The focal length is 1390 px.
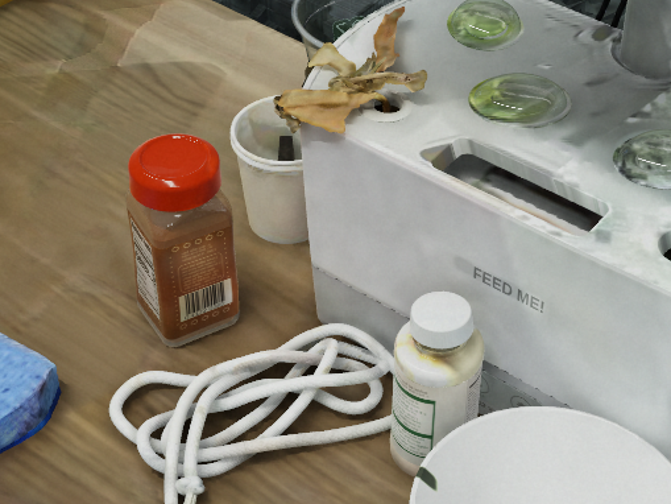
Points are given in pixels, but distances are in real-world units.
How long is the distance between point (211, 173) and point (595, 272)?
0.20 m

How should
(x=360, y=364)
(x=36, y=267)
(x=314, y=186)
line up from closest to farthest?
(x=314, y=186)
(x=360, y=364)
(x=36, y=267)

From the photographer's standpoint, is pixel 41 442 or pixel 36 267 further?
pixel 36 267

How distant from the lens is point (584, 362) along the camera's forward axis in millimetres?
612

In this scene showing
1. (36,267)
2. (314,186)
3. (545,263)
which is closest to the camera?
(545,263)

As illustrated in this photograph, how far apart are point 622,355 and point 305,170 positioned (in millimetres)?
178

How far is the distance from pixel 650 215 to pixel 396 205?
0.380ft

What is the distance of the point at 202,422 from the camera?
66.6 centimetres

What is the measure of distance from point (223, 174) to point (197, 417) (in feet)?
0.69

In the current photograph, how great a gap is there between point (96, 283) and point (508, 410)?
256 mm

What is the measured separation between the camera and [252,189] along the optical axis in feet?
2.52

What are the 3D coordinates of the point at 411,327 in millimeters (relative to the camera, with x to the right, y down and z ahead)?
(34, 34, 615)

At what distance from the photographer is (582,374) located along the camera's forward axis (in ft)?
2.03

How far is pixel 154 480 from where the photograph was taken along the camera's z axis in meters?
0.67

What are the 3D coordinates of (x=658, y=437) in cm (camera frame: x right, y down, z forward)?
(14.3, 8.2, 61.0)

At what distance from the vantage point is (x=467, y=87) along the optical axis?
2.162ft

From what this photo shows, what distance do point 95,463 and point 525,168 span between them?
250 mm

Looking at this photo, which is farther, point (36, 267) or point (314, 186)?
point (36, 267)

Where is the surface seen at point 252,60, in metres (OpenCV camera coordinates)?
(-0.055, -0.128, 0.924)

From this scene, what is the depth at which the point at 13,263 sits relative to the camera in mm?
778

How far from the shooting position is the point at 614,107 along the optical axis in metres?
0.65

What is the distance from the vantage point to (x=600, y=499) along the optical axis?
24.62 inches
